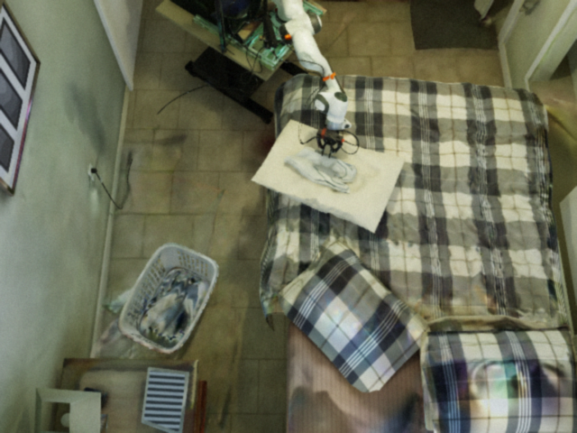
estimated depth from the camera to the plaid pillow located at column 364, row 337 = 10 feet
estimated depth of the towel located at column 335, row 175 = 11 feet
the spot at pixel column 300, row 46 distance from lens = 10 feet
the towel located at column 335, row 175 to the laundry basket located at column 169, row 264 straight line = 4 feet
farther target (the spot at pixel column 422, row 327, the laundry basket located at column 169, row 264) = the laundry basket located at column 169, row 264
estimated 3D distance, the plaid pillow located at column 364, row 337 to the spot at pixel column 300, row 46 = 5 feet
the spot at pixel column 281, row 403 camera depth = 12 feet
